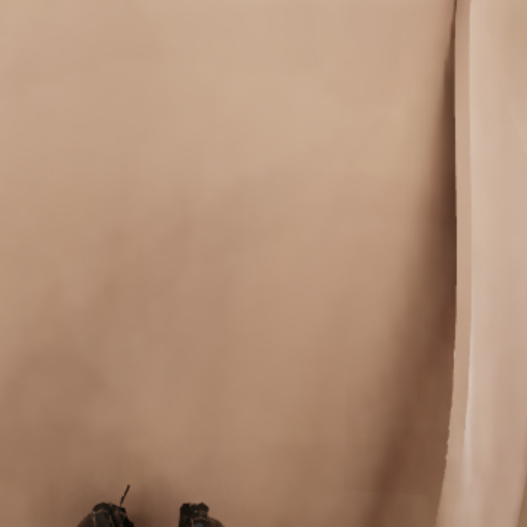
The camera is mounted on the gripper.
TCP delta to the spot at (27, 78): 0.012 meters left, 0.054 meters up, 0.005 meters forward.
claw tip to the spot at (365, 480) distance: 0.040 meters.
